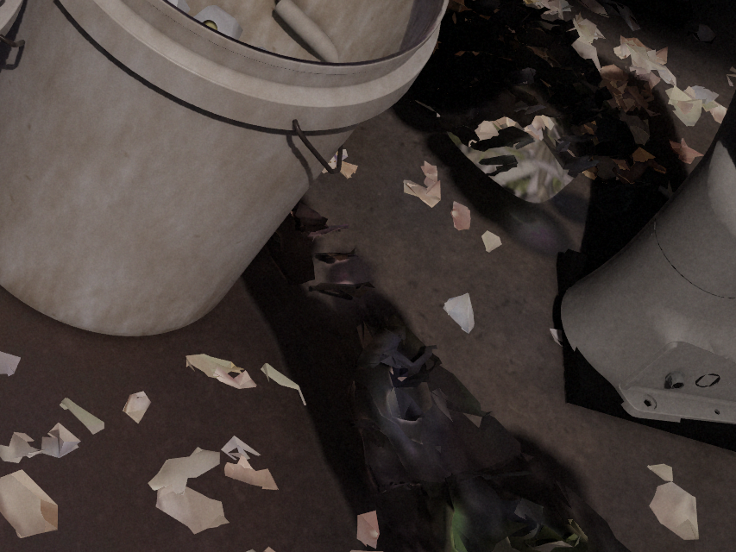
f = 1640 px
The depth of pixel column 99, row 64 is 1.12 m.
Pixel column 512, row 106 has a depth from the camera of 1.68 m.
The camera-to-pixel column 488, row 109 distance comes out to 1.67 m.
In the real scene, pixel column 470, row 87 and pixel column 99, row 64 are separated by 0.64 m, point to point.
